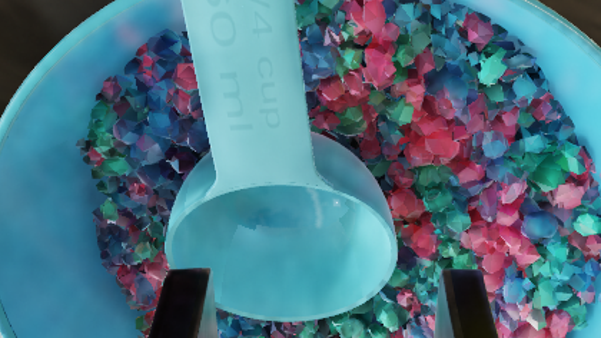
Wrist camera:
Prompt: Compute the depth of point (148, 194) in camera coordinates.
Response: 227 millimetres

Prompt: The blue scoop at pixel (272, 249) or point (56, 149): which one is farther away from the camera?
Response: the blue scoop at pixel (272, 249)

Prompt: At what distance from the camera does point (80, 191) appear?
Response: 231 millimetres

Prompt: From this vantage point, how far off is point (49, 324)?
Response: 228 millimetres

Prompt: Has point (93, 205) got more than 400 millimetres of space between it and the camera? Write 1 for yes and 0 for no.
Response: 0

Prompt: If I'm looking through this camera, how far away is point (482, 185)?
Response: 216 millimetres

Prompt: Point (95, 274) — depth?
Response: 243 millimetres

